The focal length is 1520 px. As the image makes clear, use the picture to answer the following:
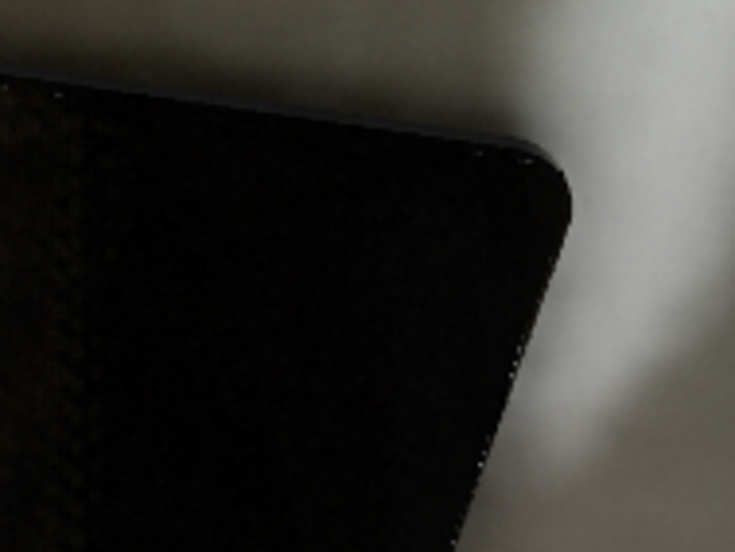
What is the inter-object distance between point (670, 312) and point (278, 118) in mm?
51

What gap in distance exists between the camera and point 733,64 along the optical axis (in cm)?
15.3

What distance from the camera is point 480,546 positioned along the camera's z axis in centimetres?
18.7

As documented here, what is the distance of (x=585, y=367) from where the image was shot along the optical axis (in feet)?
0.566

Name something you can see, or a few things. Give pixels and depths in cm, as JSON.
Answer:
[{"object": "black phone screen", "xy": [118, 398], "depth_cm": 16.3}]

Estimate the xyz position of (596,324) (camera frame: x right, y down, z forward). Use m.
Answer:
(0.025, 0.005, 0.169)

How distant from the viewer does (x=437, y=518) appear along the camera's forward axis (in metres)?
0.177

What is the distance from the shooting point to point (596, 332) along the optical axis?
0.557ft

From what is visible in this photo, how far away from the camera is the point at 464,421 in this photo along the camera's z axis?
16.9cm

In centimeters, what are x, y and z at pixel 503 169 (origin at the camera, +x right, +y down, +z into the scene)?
(1.3, -1.0, 15.1)

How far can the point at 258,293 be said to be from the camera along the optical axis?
0.516 feet

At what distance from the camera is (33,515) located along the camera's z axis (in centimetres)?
17.2
